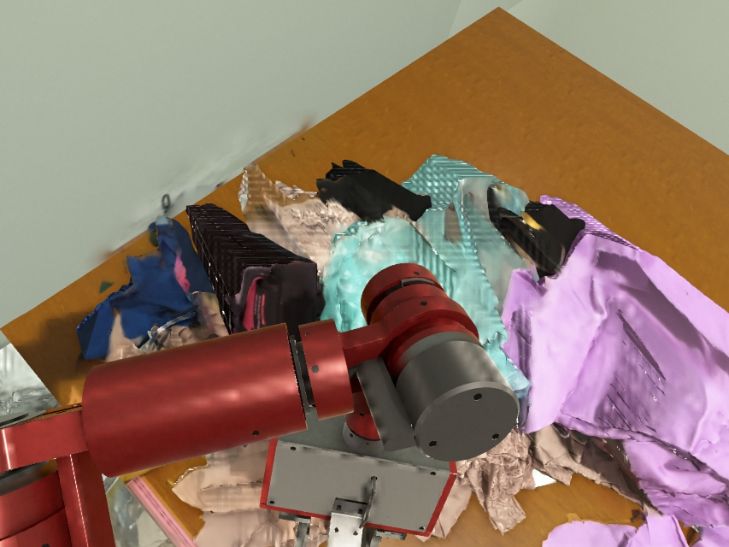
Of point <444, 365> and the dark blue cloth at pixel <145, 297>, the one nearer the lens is point <444, 365>.
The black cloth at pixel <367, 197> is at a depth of 68.2 cm.
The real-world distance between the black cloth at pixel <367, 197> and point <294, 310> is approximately 22.5 cm.
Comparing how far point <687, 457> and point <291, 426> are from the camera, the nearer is point <291, 426>.
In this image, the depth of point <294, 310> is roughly 52.9 cm.
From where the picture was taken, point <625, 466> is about 56.8 cm away.
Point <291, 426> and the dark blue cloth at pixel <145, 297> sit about 44.6 cm from each other.
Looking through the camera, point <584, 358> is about 56.8 cm away.
